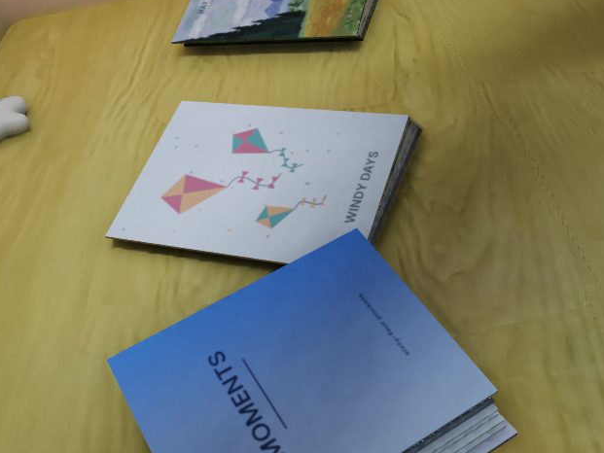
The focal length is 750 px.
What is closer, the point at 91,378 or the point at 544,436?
the point at 544,436

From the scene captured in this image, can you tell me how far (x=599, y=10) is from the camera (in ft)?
2.054

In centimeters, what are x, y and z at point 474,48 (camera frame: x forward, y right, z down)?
(61.5, 14.2, -14.7)

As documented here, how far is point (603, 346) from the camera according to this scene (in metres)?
0.378

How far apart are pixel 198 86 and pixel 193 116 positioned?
0.104 metres

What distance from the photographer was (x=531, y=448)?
34.4 cm

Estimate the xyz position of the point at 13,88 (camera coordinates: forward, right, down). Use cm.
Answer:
(70.3, -27.1, -12.9)

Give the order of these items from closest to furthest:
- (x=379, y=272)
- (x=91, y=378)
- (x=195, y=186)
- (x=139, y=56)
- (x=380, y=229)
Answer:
1. (x=379, y=272)
2. (x=91, y=378)
3. (x=380, y=229)
4. (x=195, y=186)
5. (x=139, y=56)

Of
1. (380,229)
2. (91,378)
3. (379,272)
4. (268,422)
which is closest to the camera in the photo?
(268,422)

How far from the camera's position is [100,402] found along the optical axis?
40.7cm

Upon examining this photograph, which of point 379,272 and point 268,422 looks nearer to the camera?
point 268,422

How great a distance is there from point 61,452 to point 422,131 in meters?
0.321

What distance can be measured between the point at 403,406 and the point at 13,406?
21.9cm

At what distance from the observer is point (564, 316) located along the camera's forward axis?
0.396m

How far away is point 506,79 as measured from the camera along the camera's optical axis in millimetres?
573

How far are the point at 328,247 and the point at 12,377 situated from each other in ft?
0.650

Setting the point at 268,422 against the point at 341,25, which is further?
the point at 341,25

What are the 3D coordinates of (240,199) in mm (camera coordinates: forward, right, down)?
(489, -40, -18)

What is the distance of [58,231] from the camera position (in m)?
0.527

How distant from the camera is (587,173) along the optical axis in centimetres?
47.7

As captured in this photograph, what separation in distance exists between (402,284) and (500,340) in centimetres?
6.0

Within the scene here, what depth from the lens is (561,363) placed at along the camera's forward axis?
37.5 centimetres

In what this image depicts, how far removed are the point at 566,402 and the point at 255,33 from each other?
0.432m
